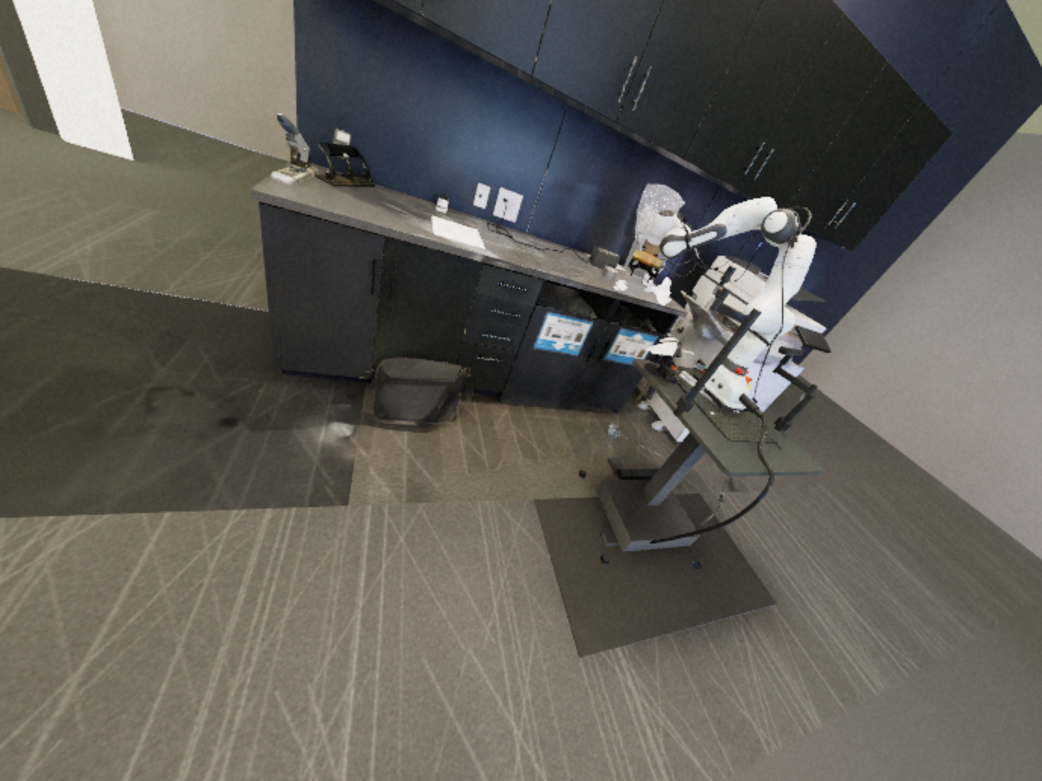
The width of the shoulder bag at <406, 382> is 0.32 m.
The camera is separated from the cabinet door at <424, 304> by 1.63 m.
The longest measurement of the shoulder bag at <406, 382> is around 0.46 m.
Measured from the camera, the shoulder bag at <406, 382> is 1.74 m away.
